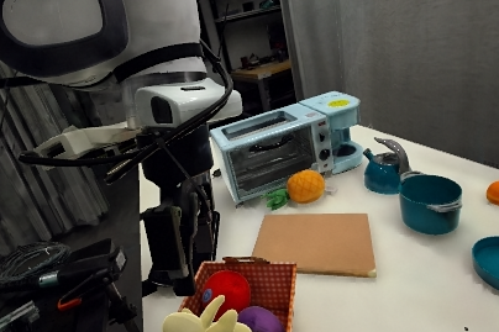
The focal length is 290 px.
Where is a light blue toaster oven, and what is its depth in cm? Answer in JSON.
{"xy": [290, 147], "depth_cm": 82.2}
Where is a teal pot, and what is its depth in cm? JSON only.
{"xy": [432, 215], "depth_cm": 58.3}
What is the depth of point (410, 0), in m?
1.264
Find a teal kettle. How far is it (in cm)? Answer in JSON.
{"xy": [390, 180], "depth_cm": 74.9}
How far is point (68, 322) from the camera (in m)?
0.502
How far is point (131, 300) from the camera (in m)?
1.650
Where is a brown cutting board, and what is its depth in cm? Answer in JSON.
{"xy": [326, 241], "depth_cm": 64.0}
